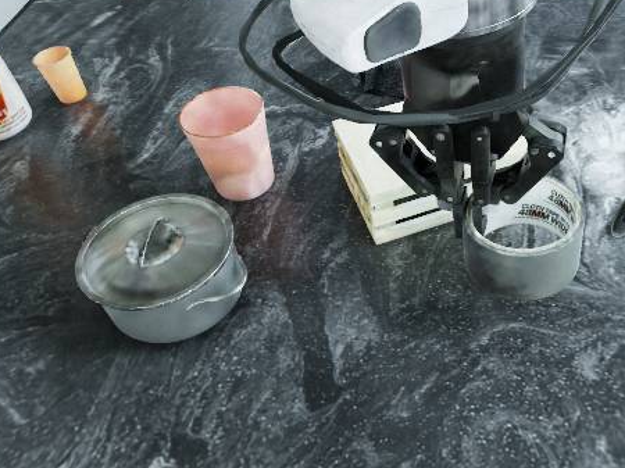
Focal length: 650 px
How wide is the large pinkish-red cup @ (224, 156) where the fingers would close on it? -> 65 mm.
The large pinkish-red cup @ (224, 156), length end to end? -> 102 mm.
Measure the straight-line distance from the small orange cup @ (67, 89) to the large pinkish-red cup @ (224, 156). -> 303 mm.
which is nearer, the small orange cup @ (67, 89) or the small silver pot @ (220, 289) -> The small silver pot.
